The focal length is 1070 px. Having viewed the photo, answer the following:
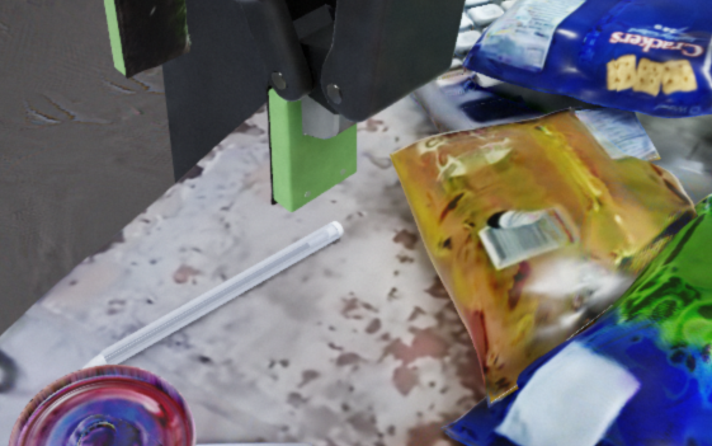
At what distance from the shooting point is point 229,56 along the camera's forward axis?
2.768ft

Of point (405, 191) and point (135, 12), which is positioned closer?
point (135, 12)

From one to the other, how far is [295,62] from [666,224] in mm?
251

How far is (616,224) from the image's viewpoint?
17.35 inches

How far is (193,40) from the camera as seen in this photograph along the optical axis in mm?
859

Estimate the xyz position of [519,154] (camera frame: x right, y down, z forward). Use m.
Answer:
(0.071, -0.030, 0.473)

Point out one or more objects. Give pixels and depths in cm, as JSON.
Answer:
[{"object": "gold packet", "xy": [479, 197], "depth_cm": 46.1}, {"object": "pen", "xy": [321, 240], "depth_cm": 48.4}]

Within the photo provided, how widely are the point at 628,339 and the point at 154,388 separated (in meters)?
0.17

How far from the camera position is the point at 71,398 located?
1.052 feet

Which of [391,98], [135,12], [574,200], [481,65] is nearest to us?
[391,98]

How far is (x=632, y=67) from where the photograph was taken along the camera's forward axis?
48.7 centimetres

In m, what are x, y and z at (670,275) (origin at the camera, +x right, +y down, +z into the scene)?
(0.116, 0.019, 0.407)

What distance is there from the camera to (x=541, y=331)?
41.9 cm

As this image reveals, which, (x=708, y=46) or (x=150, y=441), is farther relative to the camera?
(x=708, y=46)

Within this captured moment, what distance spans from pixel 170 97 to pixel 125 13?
64.9 centimetres

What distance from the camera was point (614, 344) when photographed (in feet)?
1.29

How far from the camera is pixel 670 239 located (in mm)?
433

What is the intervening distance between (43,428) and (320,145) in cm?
12.8
